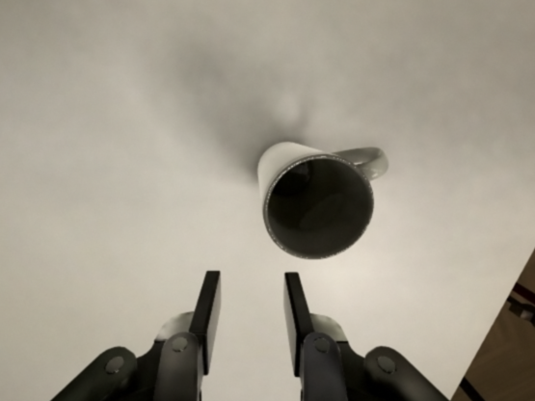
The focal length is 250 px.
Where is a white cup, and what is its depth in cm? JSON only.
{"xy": [320, 219], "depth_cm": 24.0}
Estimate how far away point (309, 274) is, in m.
0.350
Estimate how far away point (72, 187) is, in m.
0.296
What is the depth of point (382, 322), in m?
0.380
